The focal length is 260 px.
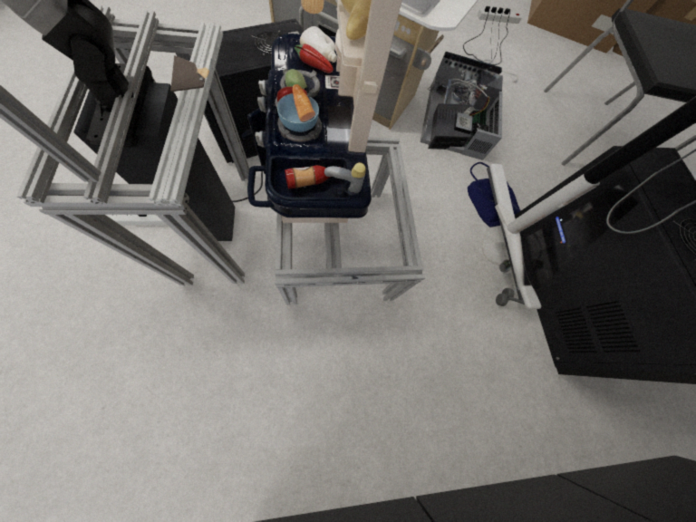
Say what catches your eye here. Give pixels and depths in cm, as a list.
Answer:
- carrot (302,103): 44.7 cm
- red sauce bottle (315,177): 44.7 cm
- tap (354,178): 41.5 cm

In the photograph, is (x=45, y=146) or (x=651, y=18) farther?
(x=651, y=18)

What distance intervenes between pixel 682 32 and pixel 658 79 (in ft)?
1.446

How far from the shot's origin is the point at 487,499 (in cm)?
65.6

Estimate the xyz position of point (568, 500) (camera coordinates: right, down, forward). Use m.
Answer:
(0.538, 0.584, 0.627)

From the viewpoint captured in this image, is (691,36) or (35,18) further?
(691,36)

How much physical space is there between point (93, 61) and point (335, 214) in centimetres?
43.5

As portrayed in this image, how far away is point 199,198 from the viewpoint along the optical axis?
0.677 meters

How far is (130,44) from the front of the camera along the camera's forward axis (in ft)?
1.864

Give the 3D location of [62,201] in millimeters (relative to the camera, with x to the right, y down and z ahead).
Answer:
(-445, -92, 401)

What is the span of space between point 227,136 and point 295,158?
509 mm

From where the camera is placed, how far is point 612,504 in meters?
0.602

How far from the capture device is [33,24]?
34.7 cm

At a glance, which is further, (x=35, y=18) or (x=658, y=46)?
(x=658, y=46)

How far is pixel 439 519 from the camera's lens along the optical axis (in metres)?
0.593

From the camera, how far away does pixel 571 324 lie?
85.0cm

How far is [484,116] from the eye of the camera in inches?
49.71

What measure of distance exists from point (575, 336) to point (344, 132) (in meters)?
0.958
